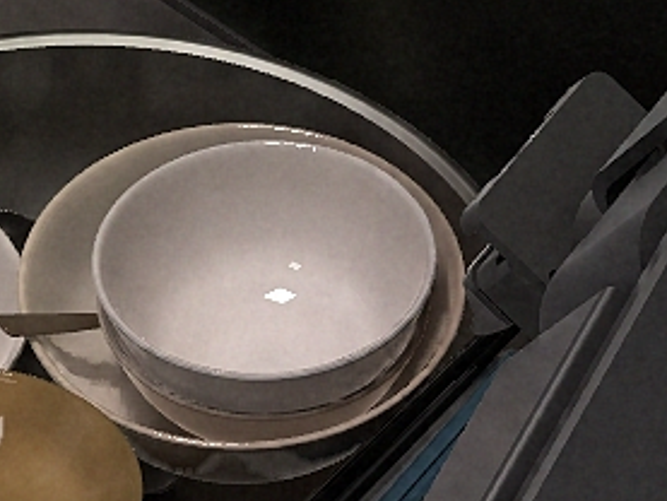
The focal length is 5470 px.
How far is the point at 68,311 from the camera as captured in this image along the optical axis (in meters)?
1.839

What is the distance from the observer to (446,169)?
6.045ft

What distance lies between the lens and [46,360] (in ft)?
5.866

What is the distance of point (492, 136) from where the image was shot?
1913 millimetres

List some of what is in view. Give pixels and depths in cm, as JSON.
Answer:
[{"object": "white bowl", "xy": [321, 283], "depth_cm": 185.4}]

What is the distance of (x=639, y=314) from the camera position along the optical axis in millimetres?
1430

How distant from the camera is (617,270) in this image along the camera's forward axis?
57.53 inches

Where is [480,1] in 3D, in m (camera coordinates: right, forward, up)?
(0.050, 1.876, 0.086)

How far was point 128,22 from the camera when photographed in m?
1.990

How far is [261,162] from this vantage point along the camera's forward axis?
184.9 cm

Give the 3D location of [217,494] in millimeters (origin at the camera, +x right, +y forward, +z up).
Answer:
(-39, 1830, -82)
